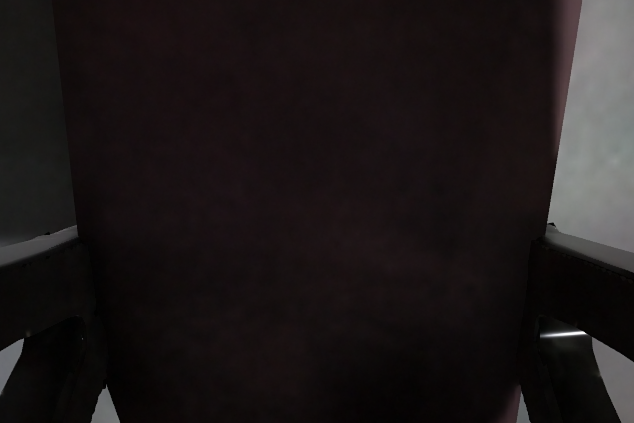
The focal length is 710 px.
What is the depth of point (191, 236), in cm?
8.6
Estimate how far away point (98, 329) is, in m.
0.089
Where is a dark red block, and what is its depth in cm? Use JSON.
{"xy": [318, 291], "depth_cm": 8.9}
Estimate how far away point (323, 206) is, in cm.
8.5
